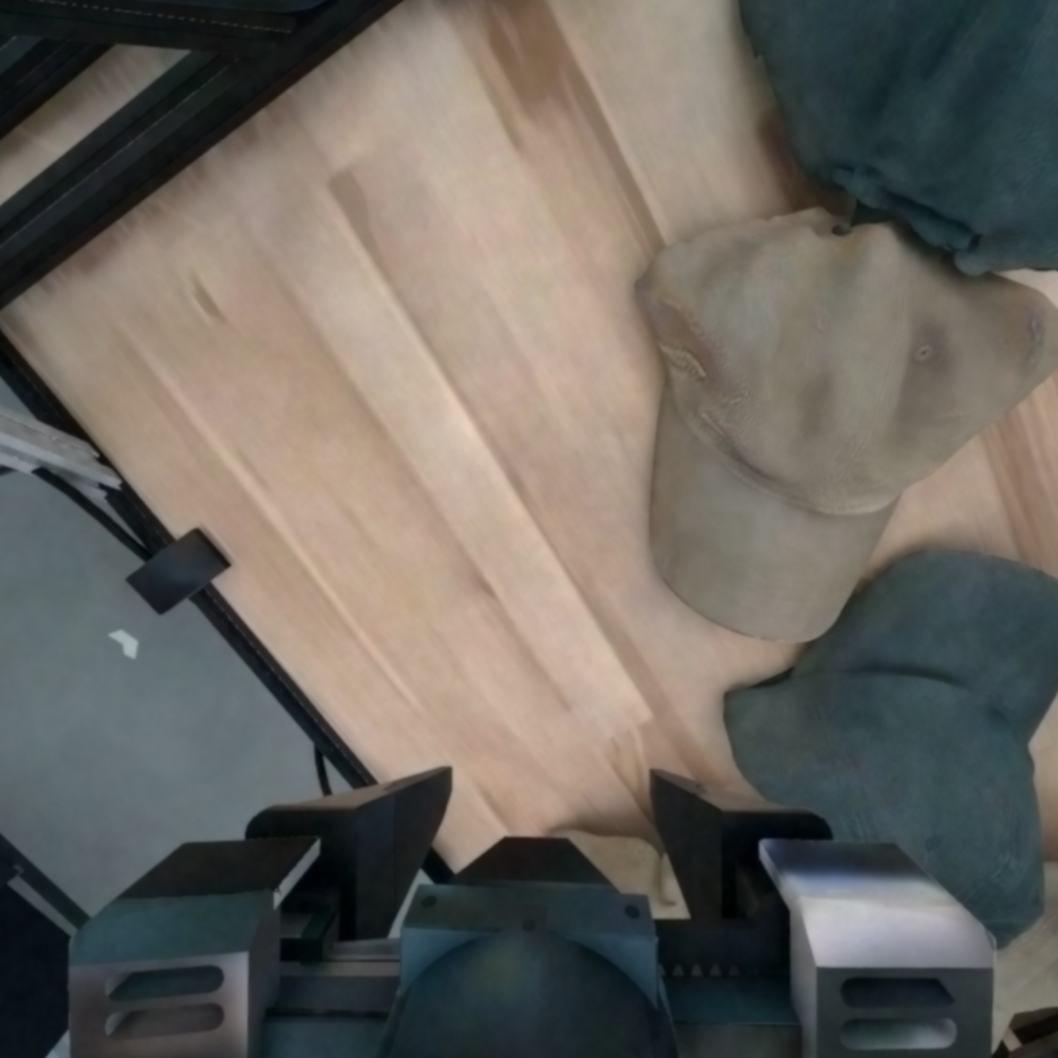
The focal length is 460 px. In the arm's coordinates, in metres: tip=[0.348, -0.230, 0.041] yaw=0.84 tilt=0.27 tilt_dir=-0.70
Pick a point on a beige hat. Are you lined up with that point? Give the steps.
Beige hat: at (892, 365)
Going straight down, the gripper lands at: (556, 636)
Gap right in the picture ≈ 0.147 m
Gap up in the picture ≈ 0.164 m
Picture right, in the arm's axes = (cos(yaw), sin(yaw)) = (cos(0.84), sin(0.84)) = (0.667, 0.745)
Picture up, in the arm's axes = (-sin(yaw), cos(yaw)) = (-0.745, 0.667)
Move = gap right × picture right + gap up × picture up = 0.147 × (0.667, 0.745) + 0.164 × (-0.745, 0.667) = (-0.024, 0.219) m
Target = tip + move = (0.348, -0.230) + (-0.024, 0.219) = (0.324, -0.011) m
Distance to move = √((-0.024)² + 0.219²) = 0.220 m
Lined up (within 0.02 m)? 0.220 ≥ 0.02, so no
